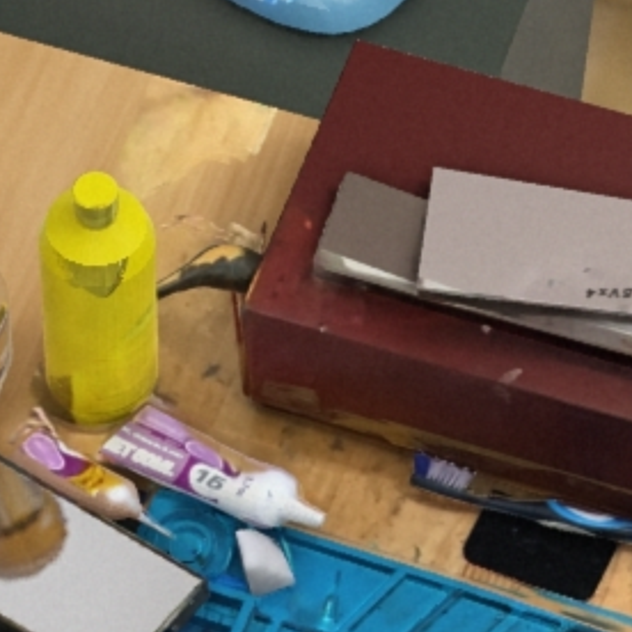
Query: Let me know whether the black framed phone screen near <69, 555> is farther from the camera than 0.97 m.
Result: Yep.
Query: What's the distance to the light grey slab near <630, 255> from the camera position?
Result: 2.02 m.
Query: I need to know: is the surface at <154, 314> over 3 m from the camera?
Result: Nope.
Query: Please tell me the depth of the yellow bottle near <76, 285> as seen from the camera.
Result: 1.98 m.
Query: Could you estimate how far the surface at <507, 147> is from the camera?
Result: 2.07 m.
